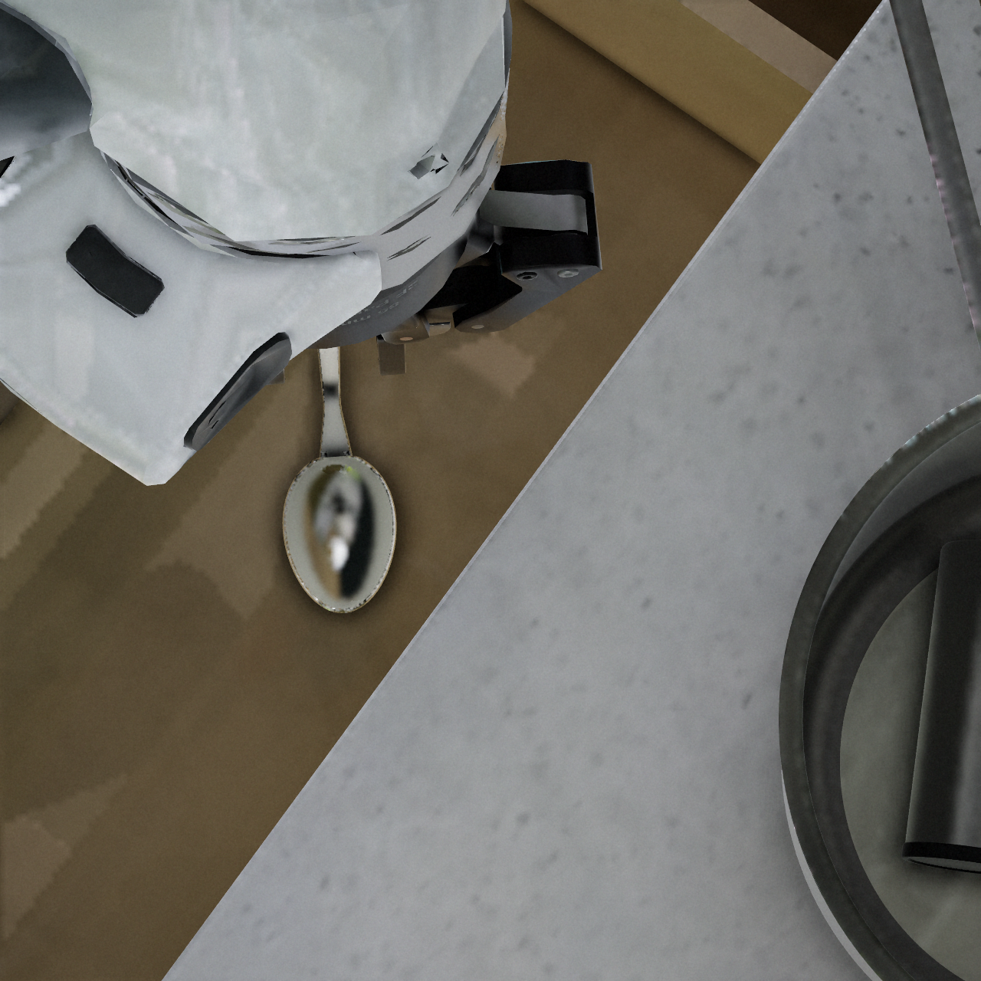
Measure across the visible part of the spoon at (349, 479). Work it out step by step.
True size ≈ 2.8 cm
Edge pixels: (293, 479), (384, 479)
Size in pixels = 384 − 293 = 91 px
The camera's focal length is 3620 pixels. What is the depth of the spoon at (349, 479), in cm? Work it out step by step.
Depth = focal length × true size / size in pixels = 3620 × 2.8 / 91 = 111.4 cm
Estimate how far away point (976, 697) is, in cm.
89.9
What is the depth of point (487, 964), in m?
0.924
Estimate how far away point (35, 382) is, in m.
0.745
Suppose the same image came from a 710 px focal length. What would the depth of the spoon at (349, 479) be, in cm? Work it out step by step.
Depth = focal length × true size / size in pixels = 710 × 2.8 / 91 = 21.8 cm
